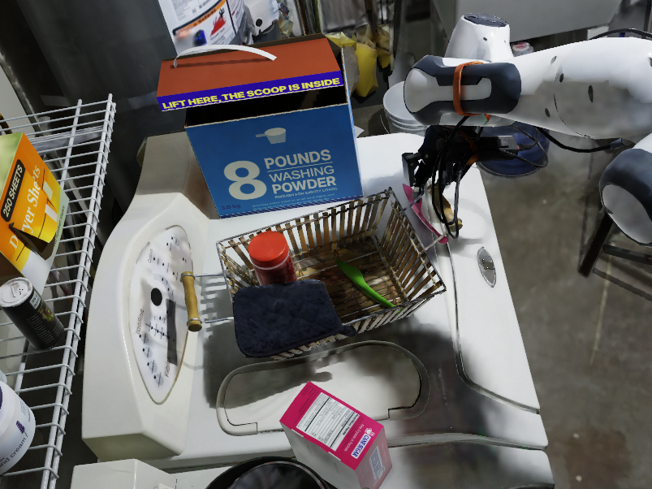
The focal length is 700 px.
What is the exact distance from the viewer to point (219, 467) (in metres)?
1.10

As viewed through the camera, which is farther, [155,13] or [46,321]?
[155,13]

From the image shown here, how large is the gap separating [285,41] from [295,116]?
166mm

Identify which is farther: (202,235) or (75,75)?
(75,75)

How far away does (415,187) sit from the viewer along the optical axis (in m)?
1.23

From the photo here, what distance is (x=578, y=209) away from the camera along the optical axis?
2481 mm

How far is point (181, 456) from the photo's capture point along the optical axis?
107.4 centimetres

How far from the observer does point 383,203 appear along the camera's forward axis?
127.0 centimetres

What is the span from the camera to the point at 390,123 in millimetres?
2605

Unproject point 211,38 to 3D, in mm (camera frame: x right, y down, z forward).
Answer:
(-249, -448, 1517)

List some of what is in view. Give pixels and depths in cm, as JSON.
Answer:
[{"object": "detergent box", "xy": [248, 127], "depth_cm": 121.6}, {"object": "pink box", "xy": [317, 436], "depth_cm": 90.5}, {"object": "basket", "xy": [386, 271], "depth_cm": 124.2}, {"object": "white appliance", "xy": [473, 262], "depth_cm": 129.2}, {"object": "dark blue cloth", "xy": [290, 309], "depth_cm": 109.1}]

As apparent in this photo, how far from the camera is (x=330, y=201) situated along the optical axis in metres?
1.37

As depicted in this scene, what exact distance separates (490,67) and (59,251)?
118.1 centimetres

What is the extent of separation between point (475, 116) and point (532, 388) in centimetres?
46.2

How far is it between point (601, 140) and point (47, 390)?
7.065 feet

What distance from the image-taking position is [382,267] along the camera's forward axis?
1250mm

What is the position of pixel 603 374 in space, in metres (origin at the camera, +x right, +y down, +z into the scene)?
(0.813, 0.381, 2.063)
